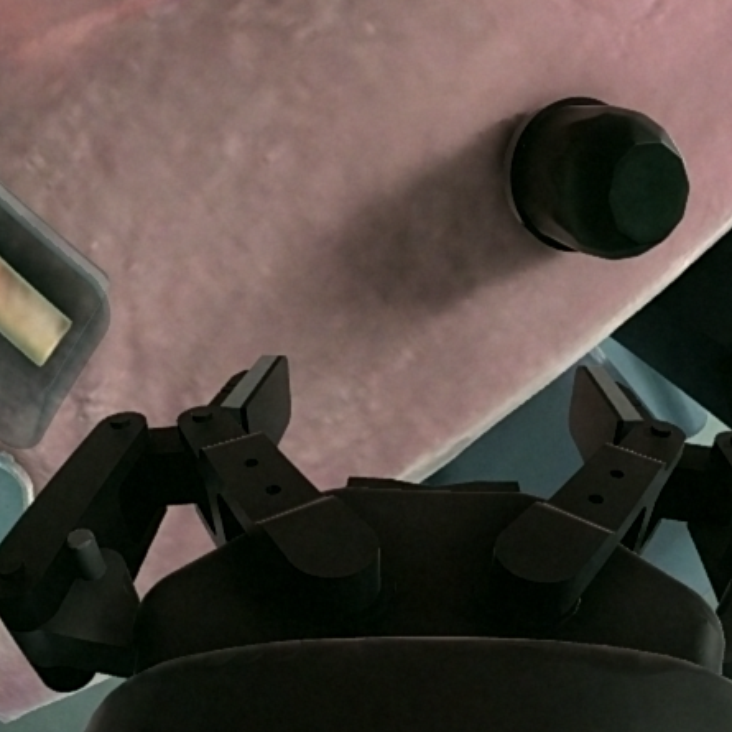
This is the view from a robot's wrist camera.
Q1. I need to know: is the black dice shaker at [612, 178] over 3 in from the camera? Reply YES or NO.
A1. YES

Q2. I need to know: is pixel [586, 393] over 7.1 in from the camera? Reply YES or NO.
A2. NO

Q3. I need to know: is pixel [435, 326] over 5 in from the camera? Reply YES or NO.
A3. YES

